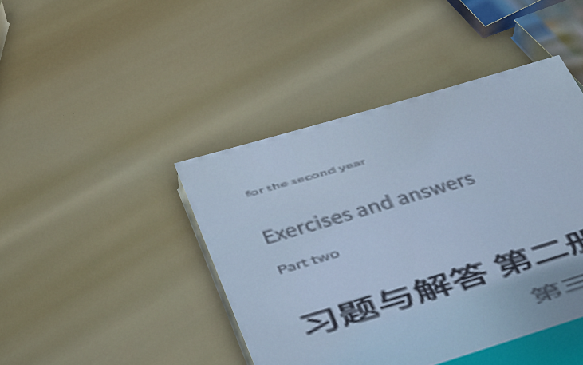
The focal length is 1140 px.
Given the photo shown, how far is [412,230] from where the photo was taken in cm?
48.1

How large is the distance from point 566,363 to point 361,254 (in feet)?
0.310

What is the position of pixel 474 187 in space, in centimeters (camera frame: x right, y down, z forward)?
(8.0, 0.2, 49.5)

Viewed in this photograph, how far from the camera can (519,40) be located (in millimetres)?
577

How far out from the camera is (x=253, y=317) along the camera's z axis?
0.455 metres

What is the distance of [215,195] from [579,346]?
0.542ft

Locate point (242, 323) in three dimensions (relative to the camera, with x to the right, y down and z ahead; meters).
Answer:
(-0.020, 0.056, 0.453)

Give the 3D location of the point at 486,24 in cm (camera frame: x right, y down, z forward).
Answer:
(9.9, -8.0, 57.5)

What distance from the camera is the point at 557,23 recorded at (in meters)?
0.569

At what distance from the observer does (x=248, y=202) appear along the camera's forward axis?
1.609ft

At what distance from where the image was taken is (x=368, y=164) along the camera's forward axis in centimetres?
50.3

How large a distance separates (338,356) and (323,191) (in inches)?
3.22

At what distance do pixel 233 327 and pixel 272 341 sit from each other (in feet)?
0.092

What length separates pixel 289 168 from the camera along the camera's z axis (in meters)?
0.501

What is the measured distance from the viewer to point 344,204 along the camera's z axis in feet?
1.606

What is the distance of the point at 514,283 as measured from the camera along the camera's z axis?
0.464 meters
